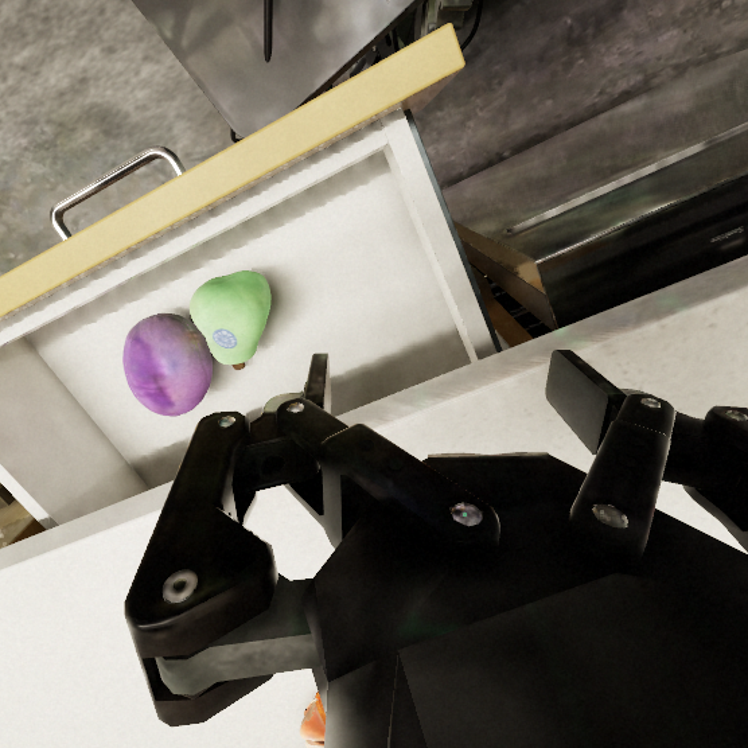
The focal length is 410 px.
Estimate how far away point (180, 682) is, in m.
0.067
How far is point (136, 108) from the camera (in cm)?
95.8
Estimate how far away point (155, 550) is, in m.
0.074
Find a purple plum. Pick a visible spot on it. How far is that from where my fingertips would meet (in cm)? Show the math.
Where the fingertips would meet: pixel (435, 360), depth ≈ 17.5 cm
Purple plum: pixel (155, 351), depth ≈ 32.0 cm
Ahead = object depth − fingertip depth = 32.0 − 17.5 = 14.5 cm
Right of the fingertips ≈ -18.7 cm
Down from the fingertips ≈ 0.5 cm
Distance = √(ahead² + right² + down²) = √(14.5² + (-18.7)² + 0.5²) = 23.7 cm
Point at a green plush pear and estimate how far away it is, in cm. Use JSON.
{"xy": [221, 311], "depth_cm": 29.9}
